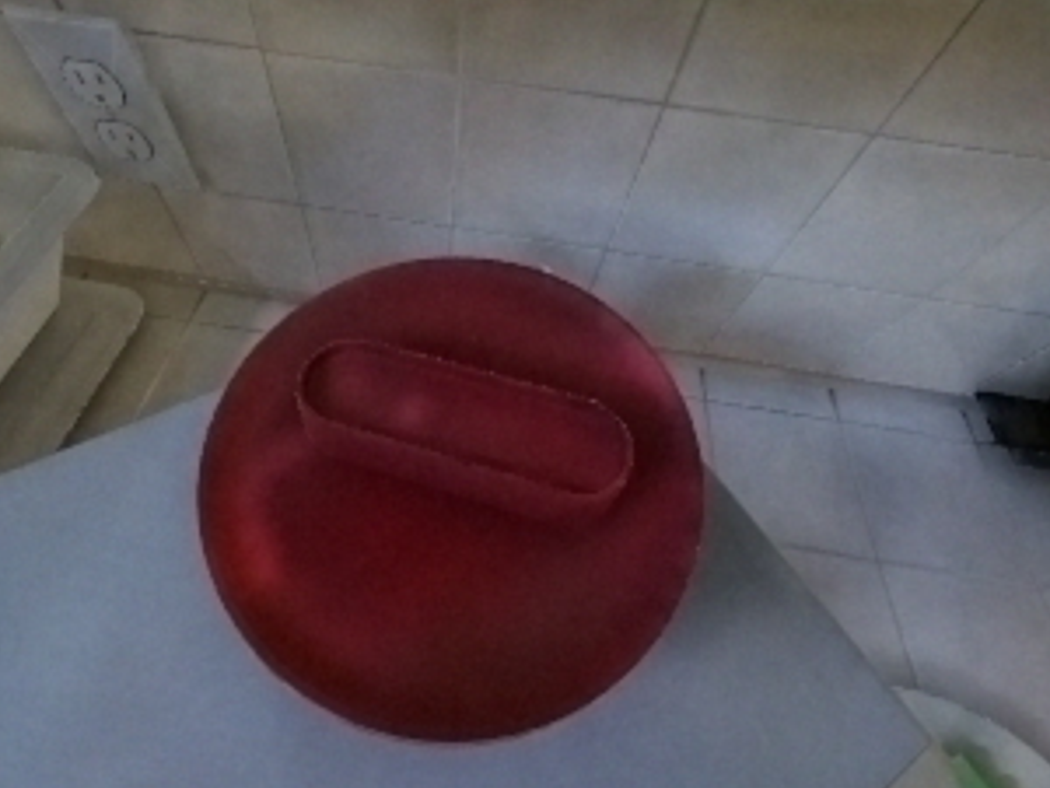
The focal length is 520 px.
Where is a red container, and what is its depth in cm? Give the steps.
Pixel: (509, 534)
Endpoints: (275, 675), (627, 322)
Apparent span = √((627 - 275)² + (675 - 322)²) = 499 px
Real span ≈ 11.6 cm
Depth = focal length · real span / apparent span = 520 · 11.6 / 499 = 12.1 cm
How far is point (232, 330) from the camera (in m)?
0.450
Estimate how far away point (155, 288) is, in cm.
47.0
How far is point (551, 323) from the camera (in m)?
0.150
